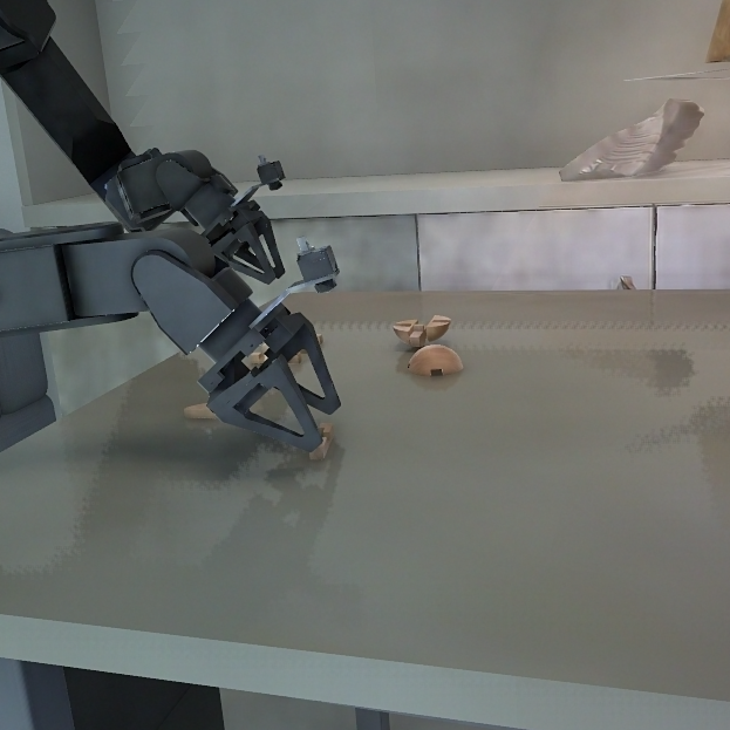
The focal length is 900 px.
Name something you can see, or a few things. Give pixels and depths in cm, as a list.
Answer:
- white ridged wedge (604, 157): 142.0 cm

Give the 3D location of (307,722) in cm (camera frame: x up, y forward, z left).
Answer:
(-63.9, 160.5, 10.3)

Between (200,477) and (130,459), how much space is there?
83 millimetres

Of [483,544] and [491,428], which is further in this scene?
[491,428]

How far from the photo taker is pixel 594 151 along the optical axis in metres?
1.423

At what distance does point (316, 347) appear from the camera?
30.51 inches

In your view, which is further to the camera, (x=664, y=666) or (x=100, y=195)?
(x=100, y=195)

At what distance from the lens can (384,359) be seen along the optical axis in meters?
0.993

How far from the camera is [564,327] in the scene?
3.514ft

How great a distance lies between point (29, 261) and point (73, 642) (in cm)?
31.3

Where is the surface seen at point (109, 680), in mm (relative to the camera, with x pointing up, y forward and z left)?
(-480, 1367, 389)

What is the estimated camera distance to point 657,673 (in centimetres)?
43.2

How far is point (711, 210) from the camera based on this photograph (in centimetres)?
134.1

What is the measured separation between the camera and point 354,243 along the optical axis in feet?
4.972

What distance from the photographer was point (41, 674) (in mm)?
657

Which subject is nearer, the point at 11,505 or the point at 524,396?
the point at 11,505

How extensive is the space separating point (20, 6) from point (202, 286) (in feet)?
2.247

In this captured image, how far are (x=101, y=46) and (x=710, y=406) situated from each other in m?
1.563
